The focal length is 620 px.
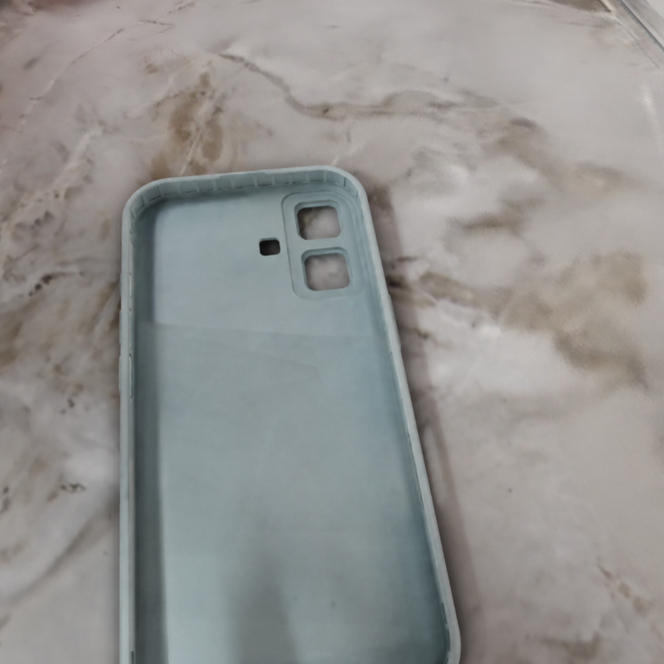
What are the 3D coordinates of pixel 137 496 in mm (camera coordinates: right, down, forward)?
(-49, 42, 155)

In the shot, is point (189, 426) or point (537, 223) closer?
point (189, 426)

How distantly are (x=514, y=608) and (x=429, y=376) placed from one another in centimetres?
6.3

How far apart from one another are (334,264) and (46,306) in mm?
88

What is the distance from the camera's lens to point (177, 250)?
0.188 meters

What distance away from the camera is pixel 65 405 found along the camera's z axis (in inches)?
6.66

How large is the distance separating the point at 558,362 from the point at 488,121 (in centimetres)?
9.7

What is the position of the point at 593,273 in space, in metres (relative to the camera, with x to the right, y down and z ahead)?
(0.083, -0.019, 0.196)

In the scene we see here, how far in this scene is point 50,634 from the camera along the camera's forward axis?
0.143m

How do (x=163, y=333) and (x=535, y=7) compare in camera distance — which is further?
(x=535, y=7)

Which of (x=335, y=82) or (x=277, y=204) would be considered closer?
(x=277, y=204)

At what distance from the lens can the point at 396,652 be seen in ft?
0.469

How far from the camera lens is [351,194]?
0.199 metres

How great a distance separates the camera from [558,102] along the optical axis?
231mm

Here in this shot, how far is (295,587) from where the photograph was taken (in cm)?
14.8

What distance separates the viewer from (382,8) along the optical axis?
0.829ft

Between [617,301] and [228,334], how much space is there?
11.9 centimetres
